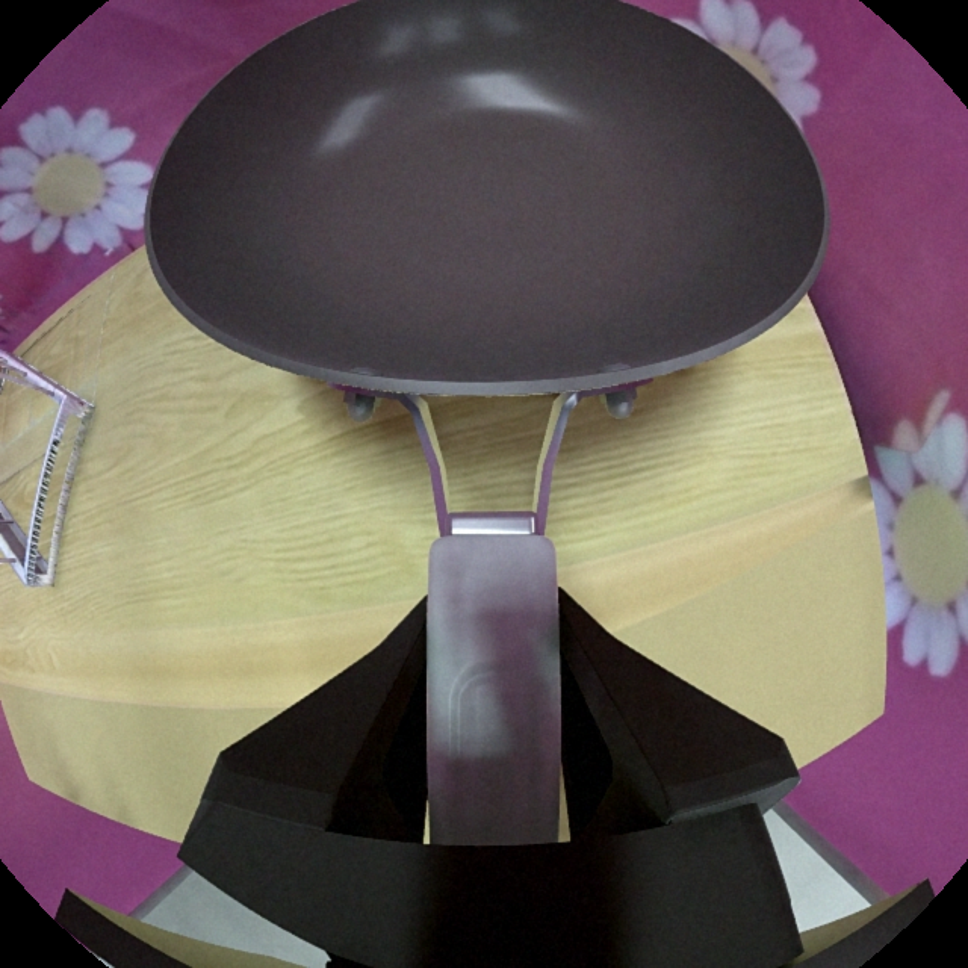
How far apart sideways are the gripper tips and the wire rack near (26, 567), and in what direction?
left: 16.9 inches

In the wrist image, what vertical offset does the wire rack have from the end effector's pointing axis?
down: 3.4 inches

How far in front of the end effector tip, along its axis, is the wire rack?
3.0 inches

